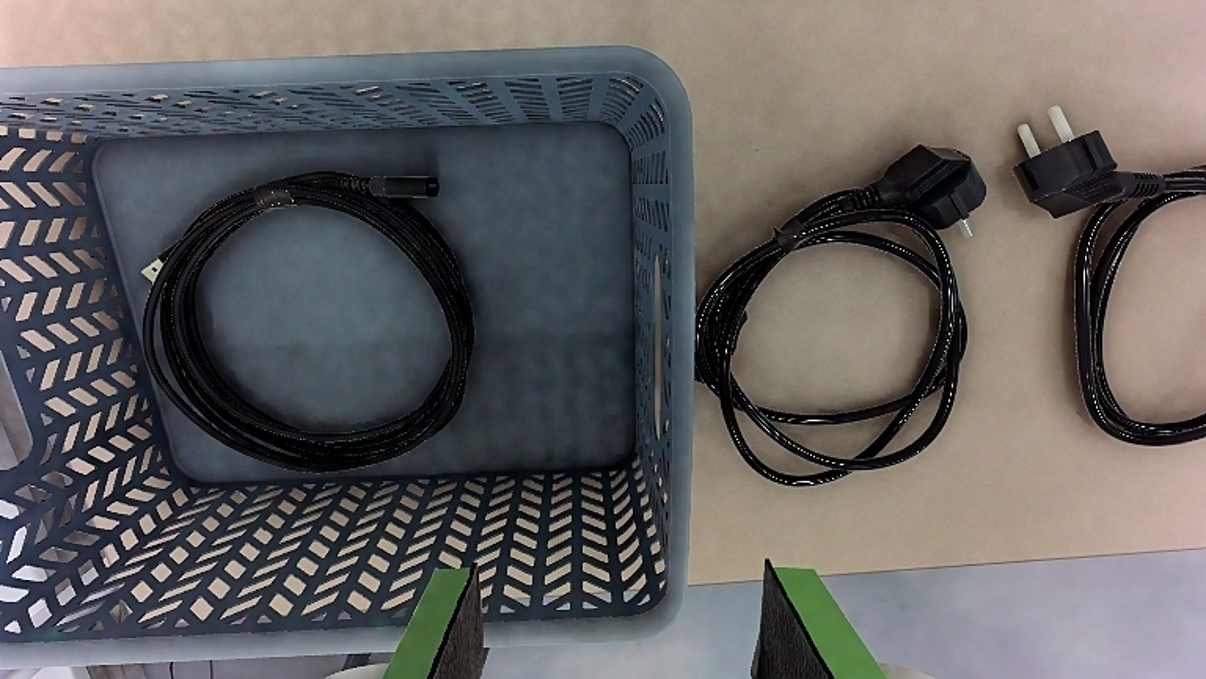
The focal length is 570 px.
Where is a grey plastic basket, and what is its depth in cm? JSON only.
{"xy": [550, 220], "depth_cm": 31.1}
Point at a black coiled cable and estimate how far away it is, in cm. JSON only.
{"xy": [928, 187], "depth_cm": 28.4}
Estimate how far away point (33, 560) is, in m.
0.265
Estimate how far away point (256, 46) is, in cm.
29.2
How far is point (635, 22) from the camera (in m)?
0.290
